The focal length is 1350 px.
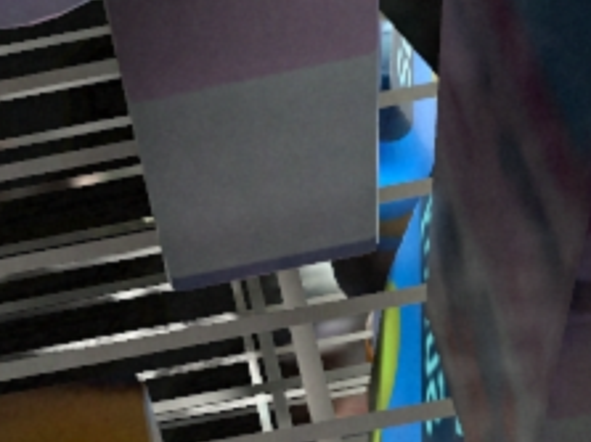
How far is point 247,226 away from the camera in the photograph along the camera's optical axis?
22.2 cm

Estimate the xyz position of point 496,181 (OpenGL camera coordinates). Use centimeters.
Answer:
(2.3, 0.5, -15.8)

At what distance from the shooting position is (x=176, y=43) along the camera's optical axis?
0.18 metres

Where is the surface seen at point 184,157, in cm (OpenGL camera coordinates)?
(-1.7, 1.0, -20.3)

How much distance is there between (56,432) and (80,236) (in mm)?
299

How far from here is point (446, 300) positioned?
0.678 feet

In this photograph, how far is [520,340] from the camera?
16.3cm

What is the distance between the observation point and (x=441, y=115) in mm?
182

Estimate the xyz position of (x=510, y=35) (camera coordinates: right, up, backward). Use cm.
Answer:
(2.1, 1.9, -13.9)

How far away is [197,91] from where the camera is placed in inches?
7.53

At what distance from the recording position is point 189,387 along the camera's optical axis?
31.70 inches

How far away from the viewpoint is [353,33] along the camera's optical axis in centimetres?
18.9

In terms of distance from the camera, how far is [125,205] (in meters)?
0.64
